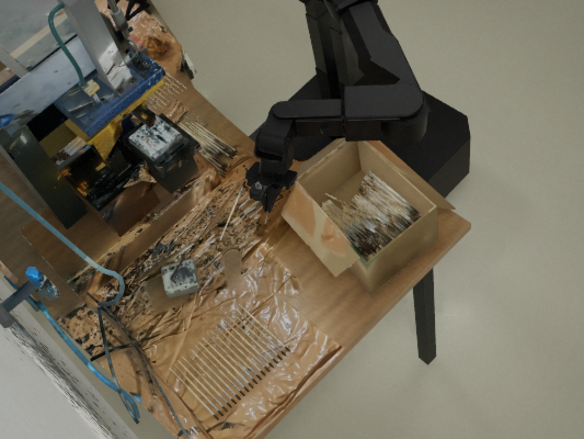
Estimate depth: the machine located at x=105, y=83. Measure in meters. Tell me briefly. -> Maybe 1.77 m.
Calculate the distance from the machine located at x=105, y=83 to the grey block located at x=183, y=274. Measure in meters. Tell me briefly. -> Somewhere around 0.50 m.
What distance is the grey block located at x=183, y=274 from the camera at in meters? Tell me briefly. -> Somewhere near 1.97 m.
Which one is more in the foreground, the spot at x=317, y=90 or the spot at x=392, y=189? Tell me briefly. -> The spot at x=392, y=189 is nearer.
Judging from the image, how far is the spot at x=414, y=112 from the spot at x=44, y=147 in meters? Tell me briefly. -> Roughly 0.84 m in a straight line.
